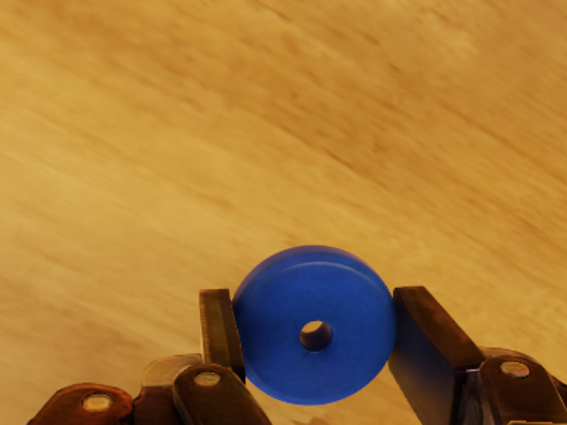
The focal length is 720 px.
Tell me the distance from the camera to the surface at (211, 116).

around 21.4 centimeters

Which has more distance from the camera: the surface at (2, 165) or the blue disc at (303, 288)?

the surface at (2, 165)

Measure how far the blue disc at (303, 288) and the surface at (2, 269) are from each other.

around 10.9 centimeters

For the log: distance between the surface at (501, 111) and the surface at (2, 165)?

around 15.2 centimeters

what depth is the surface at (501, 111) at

around 22.9 centimeters

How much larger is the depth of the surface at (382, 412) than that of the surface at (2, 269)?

around 3.7 centimeters

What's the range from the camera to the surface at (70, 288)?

around 22.3 centimeters

